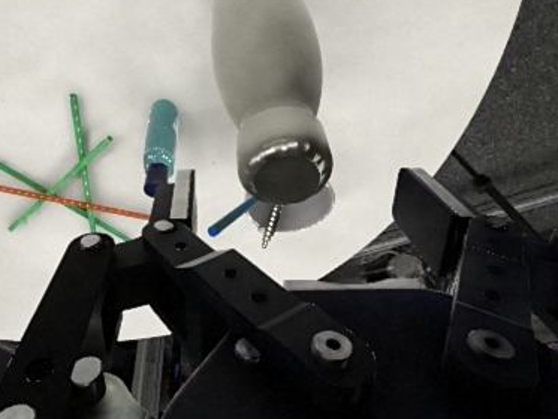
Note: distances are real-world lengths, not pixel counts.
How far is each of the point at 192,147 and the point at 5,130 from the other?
8.65 inches

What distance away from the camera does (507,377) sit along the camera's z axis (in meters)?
0.073

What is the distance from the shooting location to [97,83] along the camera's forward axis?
16.19 inches

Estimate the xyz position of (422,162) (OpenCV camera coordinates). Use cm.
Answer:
(16.9, -6.4, 56.1)

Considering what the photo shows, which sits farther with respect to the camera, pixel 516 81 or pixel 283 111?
pixel 516 81

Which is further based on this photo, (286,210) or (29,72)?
(286,210)

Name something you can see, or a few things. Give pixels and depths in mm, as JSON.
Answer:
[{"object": "small teal bottle", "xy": [165, 148], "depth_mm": 388}, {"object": "grey bottle", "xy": [261, 71], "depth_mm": 213}]

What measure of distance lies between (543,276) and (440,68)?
15.06 inches

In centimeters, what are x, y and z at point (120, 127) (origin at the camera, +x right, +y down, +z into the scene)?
(-18.7, -9.6, 45.9)

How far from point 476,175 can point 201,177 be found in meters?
0.831

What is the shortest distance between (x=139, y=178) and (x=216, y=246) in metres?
0.177

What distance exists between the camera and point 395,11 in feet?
1.320

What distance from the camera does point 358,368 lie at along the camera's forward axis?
7.1 centimetres

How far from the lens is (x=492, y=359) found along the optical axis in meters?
0.075

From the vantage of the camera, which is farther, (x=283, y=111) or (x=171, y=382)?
(x=171, y=382)

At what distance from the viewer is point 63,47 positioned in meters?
0.376

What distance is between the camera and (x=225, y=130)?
0.483m

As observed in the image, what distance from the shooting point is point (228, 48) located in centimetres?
23.2
